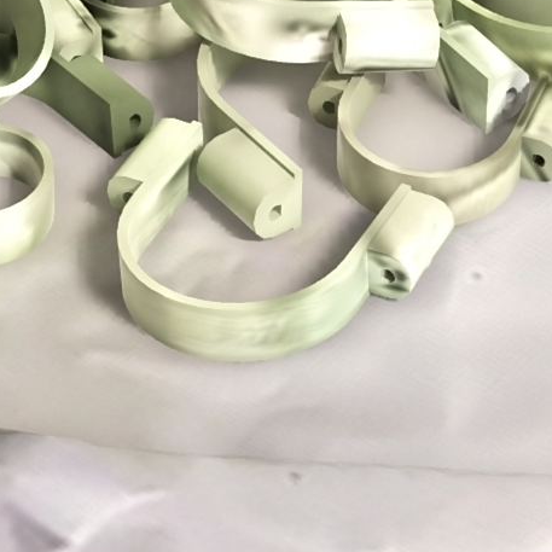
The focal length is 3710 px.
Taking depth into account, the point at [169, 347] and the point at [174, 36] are 142mm apart.
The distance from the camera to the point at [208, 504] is 1061mm.
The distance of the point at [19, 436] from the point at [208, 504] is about 61mm.
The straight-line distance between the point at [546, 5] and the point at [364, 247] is 142mm.
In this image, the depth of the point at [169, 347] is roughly 1124mm.
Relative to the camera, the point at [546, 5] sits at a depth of 1223mm.
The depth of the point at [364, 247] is 1124mm.
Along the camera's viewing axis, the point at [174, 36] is 1224mm out.
